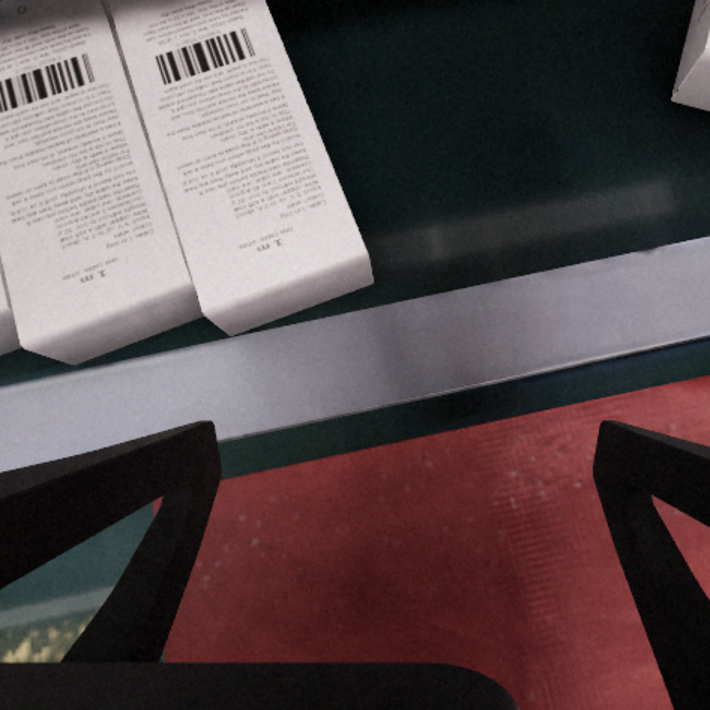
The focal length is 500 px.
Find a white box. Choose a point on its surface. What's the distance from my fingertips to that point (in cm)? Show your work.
Where the fingertips would meet: pixel (407, 447), depth ~ 11.1 cm
White box: pixel (188, 45), depth ~ 20.7 cm
Forward = object depth - fingertip depth = 20.7 - 11.1 = 9.6 cm
Right of the fingertips ~ -8.9 cm
Down from the fingertips ~ -14.6 cm
Total distance = sqrt(forward**2 + right**2 + down**2) = sqrt(9.6**2 + (-8.9)**2 + (-14.6)**2) = 19.6 cm
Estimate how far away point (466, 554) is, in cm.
17.3
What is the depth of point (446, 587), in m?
0.17
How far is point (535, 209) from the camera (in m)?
0.22
